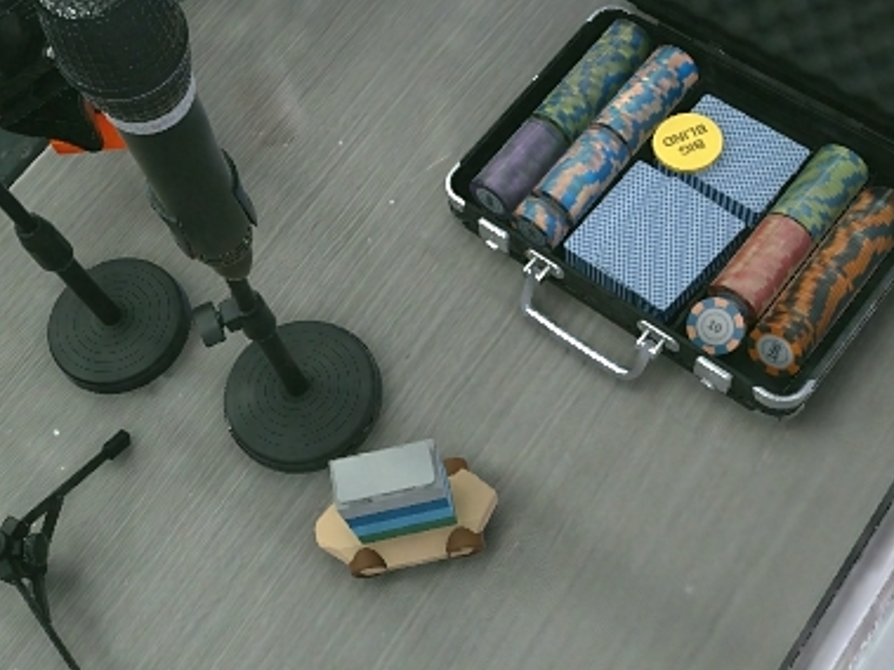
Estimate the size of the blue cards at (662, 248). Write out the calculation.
Real span ≈ 8.8 cm
Endpoints: (627, 285), (711, 200)
Span in pixels = √((711 - 627)² + (285 - 200)²) = 120 px
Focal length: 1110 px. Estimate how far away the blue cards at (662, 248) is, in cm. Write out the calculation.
Depth = focal length × real span / span in pixels = 1110 × 8.8 / 120 = 81.4 cm
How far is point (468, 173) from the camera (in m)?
0.830
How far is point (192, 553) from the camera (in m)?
0.768
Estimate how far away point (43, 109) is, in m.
0.783
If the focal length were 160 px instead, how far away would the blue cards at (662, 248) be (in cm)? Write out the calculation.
Depth = focal length × real span / span in pixels = 160 × 8.8 / 120 = 11.7 cm
